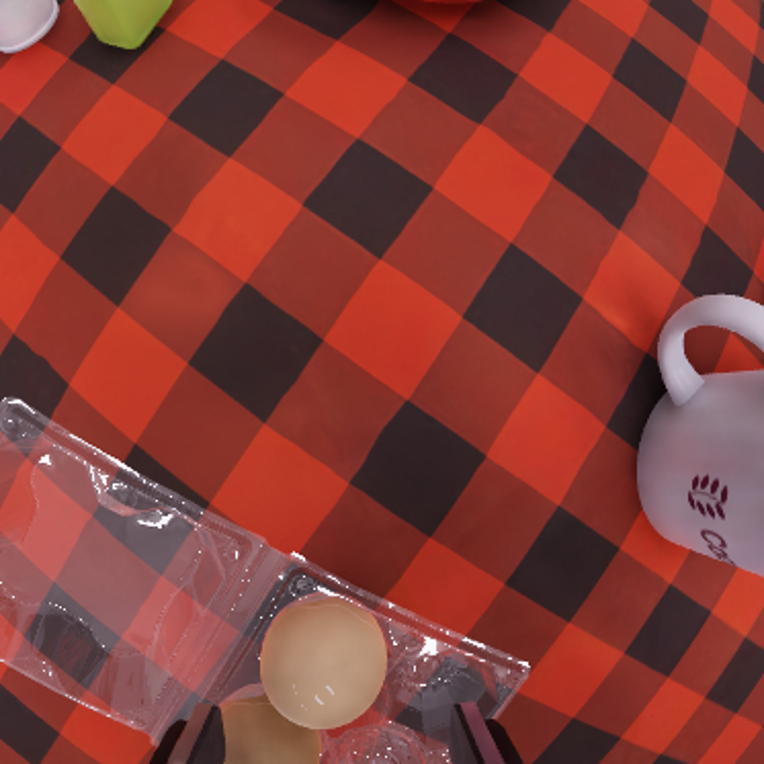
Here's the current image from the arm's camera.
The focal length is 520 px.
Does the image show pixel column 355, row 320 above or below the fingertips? above
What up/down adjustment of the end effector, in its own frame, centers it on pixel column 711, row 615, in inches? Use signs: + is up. -0.6
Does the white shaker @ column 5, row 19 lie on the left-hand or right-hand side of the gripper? left
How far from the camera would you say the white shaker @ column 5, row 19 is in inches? 7.6
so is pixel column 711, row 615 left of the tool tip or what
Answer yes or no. no
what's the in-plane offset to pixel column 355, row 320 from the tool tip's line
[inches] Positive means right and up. (+0.3, +5.3)
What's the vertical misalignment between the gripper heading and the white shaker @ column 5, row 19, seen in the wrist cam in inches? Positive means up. +11.6
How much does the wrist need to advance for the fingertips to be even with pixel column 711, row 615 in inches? 2.5
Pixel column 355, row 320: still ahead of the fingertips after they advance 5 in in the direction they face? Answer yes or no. no
